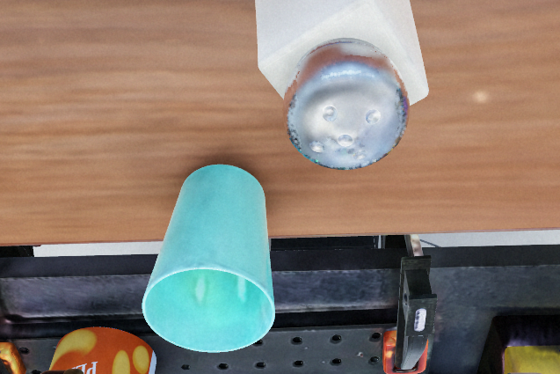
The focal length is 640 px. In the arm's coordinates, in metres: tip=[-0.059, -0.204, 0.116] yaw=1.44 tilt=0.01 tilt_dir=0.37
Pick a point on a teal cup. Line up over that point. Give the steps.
Teal cup: at (194, 296)
Going straight down, the gripper lands at: (294, 12)
Gap right in the picture ≈ -0.042 m
Gap up in the picture ≈ -0.103 m
Picture right, in the arm's axes = (cos(yaw), sin(yaw)) = (cos(1.44), sin(1.44)) = (0.130, 0.991)
Picture up, in the arm's axes = (-sin(yaw), cos(yaw)) = (-0.991, 0.130)
Move = gap right × picture right + gap up × picture up = -0.042 × (0.130, 0.991) + (-0.103) × (-0.991, 0.130) = (0.097, -0.055) m
Goal = tip + move = (-0.059, -0.204) + (0.097, -0.055) = (0.038, -0.259) m
Length of the move = √(0.097² + (-0.055)²) = 0.112 m
Lined up to begin with (within 0.02 m)? 0.112 ≥ 0.02, so no
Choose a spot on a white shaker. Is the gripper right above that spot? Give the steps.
White shaker: at (367, 89)
Going straight down, the gripper lands at: (294, 12)
Gap right in the picture ≈ 0.013 m
Gap up in the picture ≈ 0.037 m (measured in the arm's xy plane; from this camera angle, the point appears below the landing spot)
Picture right, in the arm's axes = (cos(yaw), sin(yaw)) = (cos(1.44), sin(1.44)) = (0.130, 0.991)
Picture up, in the arm's axes = (-sin(yaw), cos(yaw)) = (-0.991, 0.130)
Move = gap right × picture right + gap up × picture up = 0.013 × (0.130, 0.991) + 0.037 × (-0.991, 0.130) = (-0.035, 0.018) m
Goal = tip + move = (-0.059, -0.204) + (-0.035, 0.018) = (-0.094, -0.186) m
Length of the move = √((-0.035)² + 0.018²) = 0.039 m
Lined up (within 0.02 m)? 0.039 ≥ 0.02, so no
